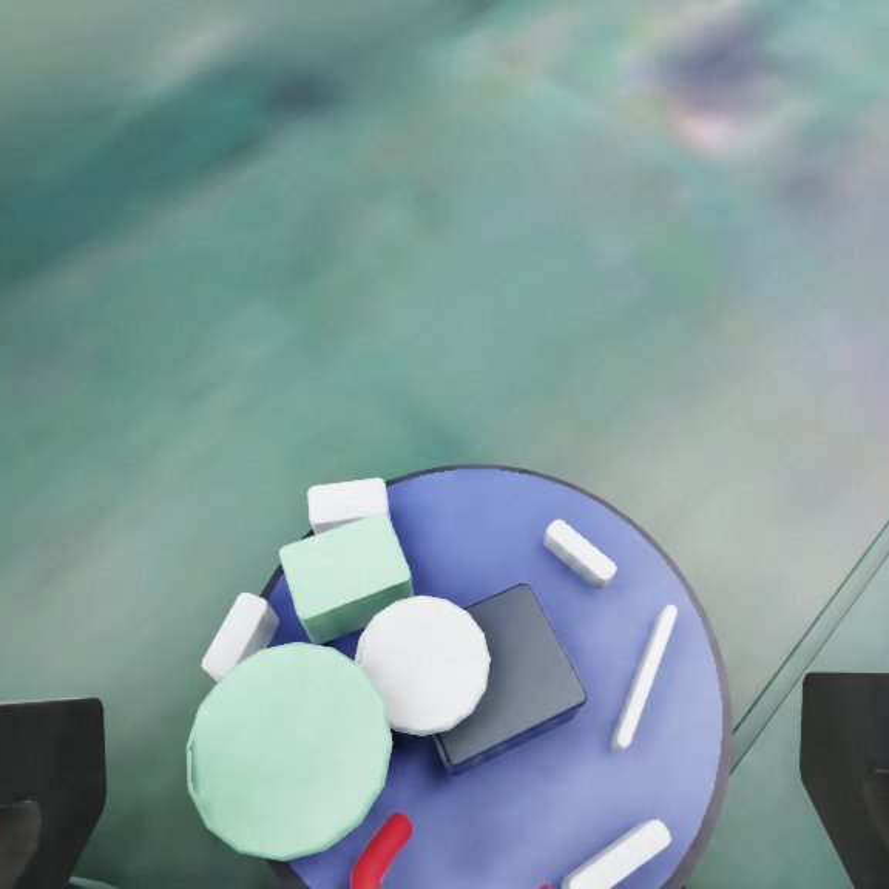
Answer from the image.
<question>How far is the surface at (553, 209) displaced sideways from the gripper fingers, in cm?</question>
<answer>Should be 2.6 cm right.</answer>
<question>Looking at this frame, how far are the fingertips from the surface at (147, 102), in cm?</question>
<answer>Distance is 20.2 cm.</answer>
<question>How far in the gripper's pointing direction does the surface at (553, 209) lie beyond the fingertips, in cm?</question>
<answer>10.7 cm forward.</answer>
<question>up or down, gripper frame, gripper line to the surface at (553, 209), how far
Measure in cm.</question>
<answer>Nudge it 9.1 cm up.</answer>
